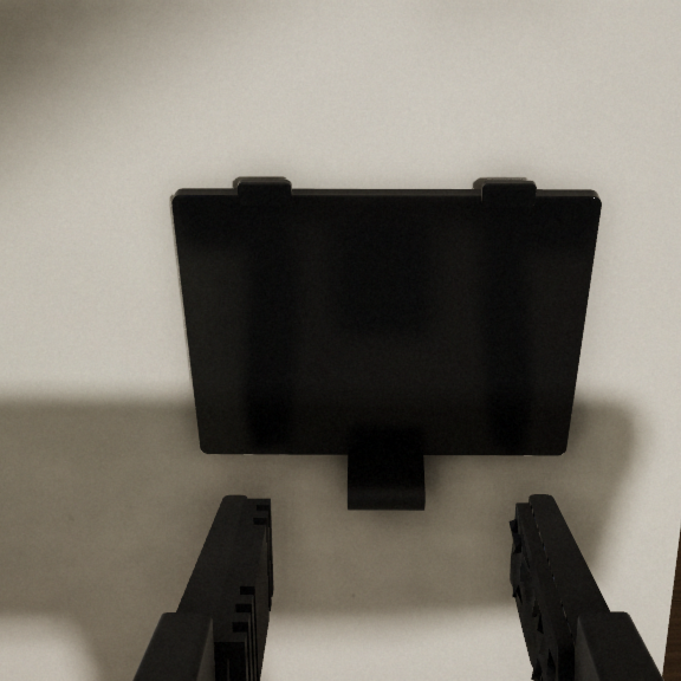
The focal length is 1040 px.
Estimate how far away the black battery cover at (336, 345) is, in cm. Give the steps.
Actual span ≈ 6.0 cm
Edge pixels: (187, 345), (581, 345)
Span in the image = 581 − 187 = 394 px
Distance from the camera = focal length × actual span ÷ span in the image = 1040 × 6.0 ÷ 394 = 15.8 cm
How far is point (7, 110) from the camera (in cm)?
14.0
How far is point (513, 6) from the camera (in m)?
0.131
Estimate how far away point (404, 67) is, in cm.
13.6
